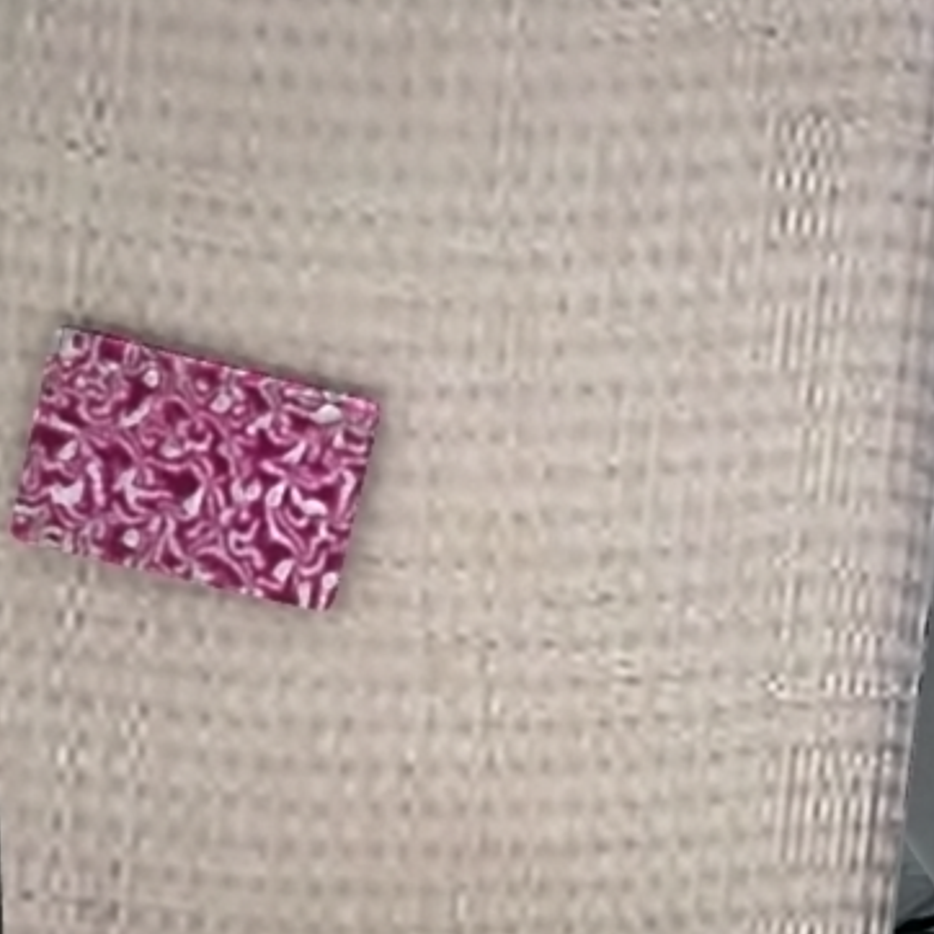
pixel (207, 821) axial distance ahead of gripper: 28.6 centimetres.
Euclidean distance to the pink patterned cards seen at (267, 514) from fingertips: 29.0 centimetres.
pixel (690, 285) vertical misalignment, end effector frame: Up 3.0 centimetres.
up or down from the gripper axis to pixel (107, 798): Down.
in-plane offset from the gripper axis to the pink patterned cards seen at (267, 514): Left 6.2 centimetres, then down 3.0 centimetres.
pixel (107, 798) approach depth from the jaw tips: 28.6 centimetres.
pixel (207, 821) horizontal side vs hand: Left.
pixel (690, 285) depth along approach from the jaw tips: 29.2 centimetres.
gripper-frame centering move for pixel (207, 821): Left 8.0 centimetres, then down 11.7 centimetres.
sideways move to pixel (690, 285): Right 5.1 centimetres.
